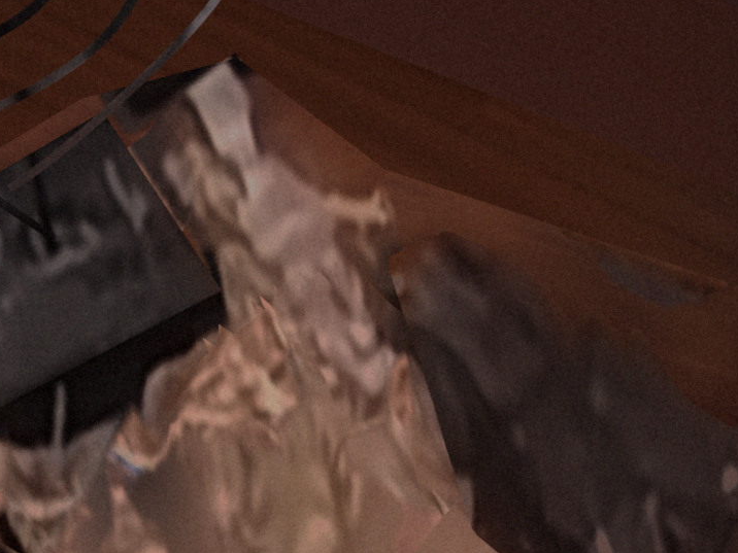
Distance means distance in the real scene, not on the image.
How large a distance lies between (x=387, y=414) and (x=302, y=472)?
0.05 meters

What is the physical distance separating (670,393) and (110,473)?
0.806ft

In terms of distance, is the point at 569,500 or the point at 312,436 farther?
the point at 312,436

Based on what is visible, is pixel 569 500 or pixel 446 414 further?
pixel 446 414

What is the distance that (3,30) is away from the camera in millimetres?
317

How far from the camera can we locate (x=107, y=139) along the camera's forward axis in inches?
18.28

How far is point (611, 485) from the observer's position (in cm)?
39.9

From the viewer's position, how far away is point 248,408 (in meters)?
0.44

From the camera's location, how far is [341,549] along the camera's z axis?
0.41m

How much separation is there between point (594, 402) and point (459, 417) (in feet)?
0.19

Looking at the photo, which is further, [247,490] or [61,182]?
[61,182]

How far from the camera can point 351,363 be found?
1.482 feet

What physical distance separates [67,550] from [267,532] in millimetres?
81

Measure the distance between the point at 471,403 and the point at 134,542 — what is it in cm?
15.3

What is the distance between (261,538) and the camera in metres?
0.41

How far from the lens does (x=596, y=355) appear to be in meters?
0.43

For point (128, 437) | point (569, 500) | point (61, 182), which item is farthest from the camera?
point (61, 182)

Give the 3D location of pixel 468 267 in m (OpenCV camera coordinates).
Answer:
(0.046, -0.004, 0.447)

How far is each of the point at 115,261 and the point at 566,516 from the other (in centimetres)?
22.7

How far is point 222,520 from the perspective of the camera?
0.41 metres

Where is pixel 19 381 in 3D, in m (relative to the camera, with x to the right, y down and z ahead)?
(-0.150, 0.045, 0.415)

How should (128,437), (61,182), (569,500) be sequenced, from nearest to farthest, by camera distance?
(569,500) < (128,437) < (61,182)

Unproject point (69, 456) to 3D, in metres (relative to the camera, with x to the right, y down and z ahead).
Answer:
(-0.127, 0.076, 0.410)
